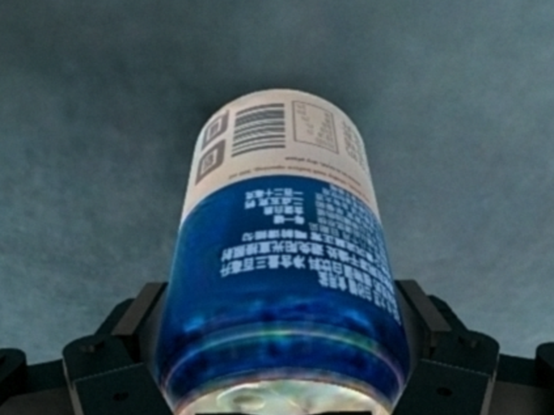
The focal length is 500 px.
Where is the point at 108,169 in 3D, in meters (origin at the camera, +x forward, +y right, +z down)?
(0.234, -0.078, -0.017)

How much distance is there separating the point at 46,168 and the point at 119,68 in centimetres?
6.6

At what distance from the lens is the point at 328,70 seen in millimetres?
201

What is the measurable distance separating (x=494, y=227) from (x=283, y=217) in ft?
0.572

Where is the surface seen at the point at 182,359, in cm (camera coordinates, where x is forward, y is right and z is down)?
(11.3, -2.1, 3.4)

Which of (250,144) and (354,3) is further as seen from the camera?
(354,3)

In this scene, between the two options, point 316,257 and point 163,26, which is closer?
point 316,257

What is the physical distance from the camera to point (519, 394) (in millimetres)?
101

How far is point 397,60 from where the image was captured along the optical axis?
0.198 m

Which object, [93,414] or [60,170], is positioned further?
[60,170]

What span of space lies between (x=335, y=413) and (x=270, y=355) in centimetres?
2.2

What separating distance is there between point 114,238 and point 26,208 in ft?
0.144

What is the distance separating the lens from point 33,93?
0.208 meters

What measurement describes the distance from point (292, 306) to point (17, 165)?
0.590 feet

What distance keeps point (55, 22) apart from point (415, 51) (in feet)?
0.448

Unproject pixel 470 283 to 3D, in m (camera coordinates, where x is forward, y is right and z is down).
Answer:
(0.290, 0.113, 0.044)

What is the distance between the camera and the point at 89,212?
25.2cm

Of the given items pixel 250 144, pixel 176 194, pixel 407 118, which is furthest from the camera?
pixel 176 194

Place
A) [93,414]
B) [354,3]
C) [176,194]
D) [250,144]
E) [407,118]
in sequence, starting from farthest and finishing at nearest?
[176,194] > [407,118] > [354,3] > [250,144] > [93,414]

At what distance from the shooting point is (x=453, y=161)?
0.231m

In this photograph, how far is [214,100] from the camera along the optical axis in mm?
210

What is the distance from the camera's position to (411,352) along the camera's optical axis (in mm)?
127

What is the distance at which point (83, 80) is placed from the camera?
0.204 m
